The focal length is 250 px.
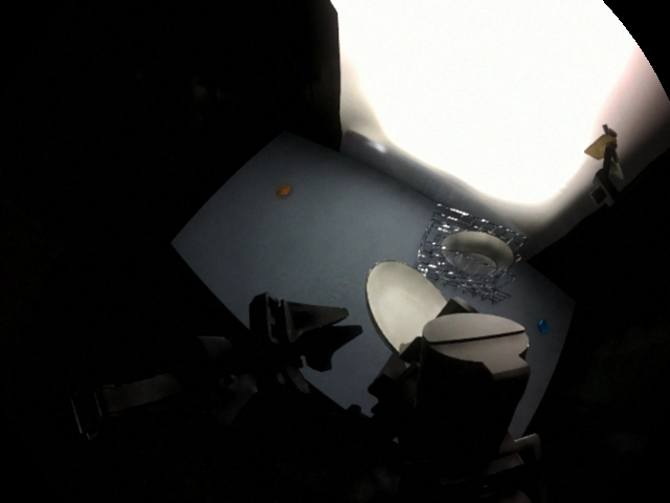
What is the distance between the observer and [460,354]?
92 mm

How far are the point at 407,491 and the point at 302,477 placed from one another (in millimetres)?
1159

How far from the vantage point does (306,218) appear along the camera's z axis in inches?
28.26

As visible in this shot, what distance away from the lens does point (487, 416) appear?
0.246ft

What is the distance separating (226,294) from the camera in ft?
2.111

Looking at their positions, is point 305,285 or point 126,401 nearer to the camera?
point 126,401

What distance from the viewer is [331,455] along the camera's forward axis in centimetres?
83.8

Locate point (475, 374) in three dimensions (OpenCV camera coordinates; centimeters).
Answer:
(5.8, 5.1, 8.5)

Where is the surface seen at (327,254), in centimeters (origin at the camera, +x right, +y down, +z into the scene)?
(-2.1, 0.7, 66.6)

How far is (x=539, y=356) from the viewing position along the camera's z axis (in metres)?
0.483

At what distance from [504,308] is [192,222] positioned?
0.986 metres

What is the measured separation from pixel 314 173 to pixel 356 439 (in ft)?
2.406

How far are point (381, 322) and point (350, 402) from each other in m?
0.321

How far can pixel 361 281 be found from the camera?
626 mm

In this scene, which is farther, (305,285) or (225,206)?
(225,206)

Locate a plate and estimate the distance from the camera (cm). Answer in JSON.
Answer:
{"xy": [490, 249], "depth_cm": 45.8}

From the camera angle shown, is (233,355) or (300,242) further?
(300,242)

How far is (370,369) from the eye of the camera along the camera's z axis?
1.760ft
